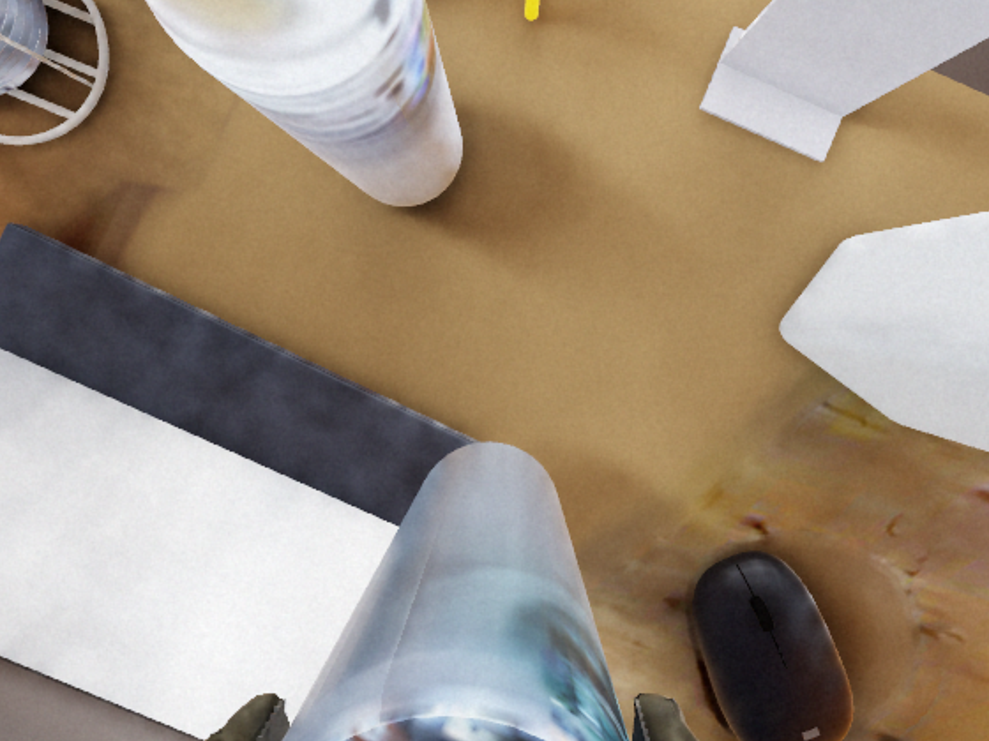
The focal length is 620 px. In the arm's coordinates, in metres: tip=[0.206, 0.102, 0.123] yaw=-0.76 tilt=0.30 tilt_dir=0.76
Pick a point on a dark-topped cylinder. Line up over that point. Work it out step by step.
Dark-topped cylinder: at (509, 531)
Going straight down, the gripper lands at: (488, 486)
Error right in the image ≈ 0.007 m
Error up in the image ≈ 0.016 m, after correcting for the viewing angle (in raw pixels, the point is below the landing spot)
Image right, in the arm's axes = (cos(yaw), sin(yaw)) = (cos(-0.76), sin(-0.76)) = (0.725, -0.689)
Image up, in the arm's axes = (-sin(yaw), cos(yaw)) = (0.689, 0.725)
Move = error right × image right + error up × image up = 0.007 × (0.725, -0.689) + 0.016 × (0.689, 0.725) = (0.016, 0.007) m
New position = tip + move = (0.206, 0.102) + (0.016, 0.007) = (0.222, 0.109) m
Distance to move = √(0.016² + 0.007²) = 0.017 m
Lined up before moving (within 0.02 m)? 0.017 < 0.02, so yes
